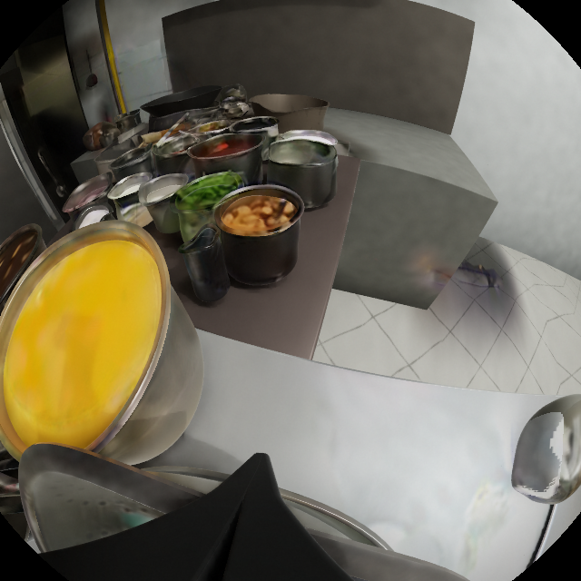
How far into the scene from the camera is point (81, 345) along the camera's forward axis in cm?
12.1

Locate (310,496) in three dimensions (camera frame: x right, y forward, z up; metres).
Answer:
(0.016, 0.154, -0.165)

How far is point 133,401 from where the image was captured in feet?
0.289

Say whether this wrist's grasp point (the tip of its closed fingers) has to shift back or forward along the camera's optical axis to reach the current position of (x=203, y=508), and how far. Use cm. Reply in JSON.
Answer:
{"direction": "back", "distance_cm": 4.0}

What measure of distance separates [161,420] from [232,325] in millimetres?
254

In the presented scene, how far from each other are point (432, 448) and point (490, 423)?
0.078m

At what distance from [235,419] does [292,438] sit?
52mm

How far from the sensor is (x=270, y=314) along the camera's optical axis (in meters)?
0.384

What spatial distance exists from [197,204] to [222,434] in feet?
1.138

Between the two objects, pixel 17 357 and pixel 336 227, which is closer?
pixel 17 357

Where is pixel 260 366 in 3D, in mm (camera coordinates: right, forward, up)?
(-27, 226, -70)

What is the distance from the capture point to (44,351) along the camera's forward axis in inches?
4.56

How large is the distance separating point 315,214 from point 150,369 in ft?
1.627

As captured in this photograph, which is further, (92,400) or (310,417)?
(310,417)

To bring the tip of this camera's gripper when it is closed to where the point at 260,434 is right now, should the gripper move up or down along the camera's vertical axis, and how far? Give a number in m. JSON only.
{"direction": "down", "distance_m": 0.061}

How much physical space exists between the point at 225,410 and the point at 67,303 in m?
0.161

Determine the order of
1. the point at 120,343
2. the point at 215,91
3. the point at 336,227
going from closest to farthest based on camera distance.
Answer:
the point at 120,343 < the point at 336,227 < the point at 215,91

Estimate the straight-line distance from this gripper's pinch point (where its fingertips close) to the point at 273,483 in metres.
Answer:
0.029

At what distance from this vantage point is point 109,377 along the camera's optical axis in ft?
0.363

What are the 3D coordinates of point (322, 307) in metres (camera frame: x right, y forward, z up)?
(0.050, 0.391, -0.026)

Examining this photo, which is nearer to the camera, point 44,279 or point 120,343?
point 120,343

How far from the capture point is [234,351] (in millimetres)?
234

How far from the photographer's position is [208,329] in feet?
1.211

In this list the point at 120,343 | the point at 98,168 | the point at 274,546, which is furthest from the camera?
the point at 98,168

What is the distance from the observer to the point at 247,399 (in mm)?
206

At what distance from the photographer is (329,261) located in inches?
17.66

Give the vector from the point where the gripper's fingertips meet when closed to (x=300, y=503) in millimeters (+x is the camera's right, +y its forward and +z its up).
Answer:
(14, 23, -46)
